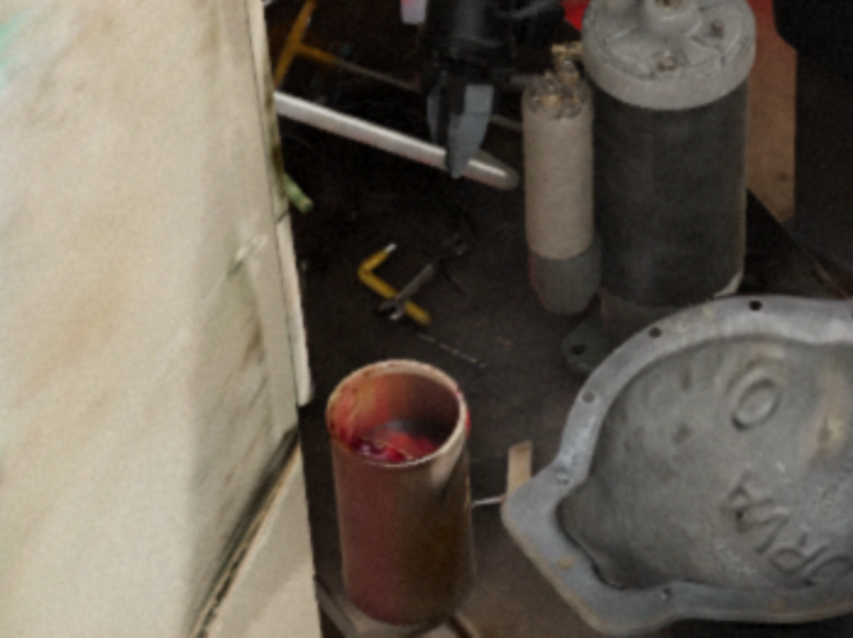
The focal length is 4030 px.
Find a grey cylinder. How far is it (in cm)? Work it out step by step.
Position in the image: (592, 150)
Opposite edges: (526, 168), (747, 168)
Span in the image = 747 − 526 = 221 px
Real span ≈ 18.0 cm
Depth = focal length × real span ÷ span in the image = 4030 × 18.0 ÷ 221 = 328.2 cm
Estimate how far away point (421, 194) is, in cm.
355.8
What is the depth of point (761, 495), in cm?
320.5
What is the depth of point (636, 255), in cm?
323.9
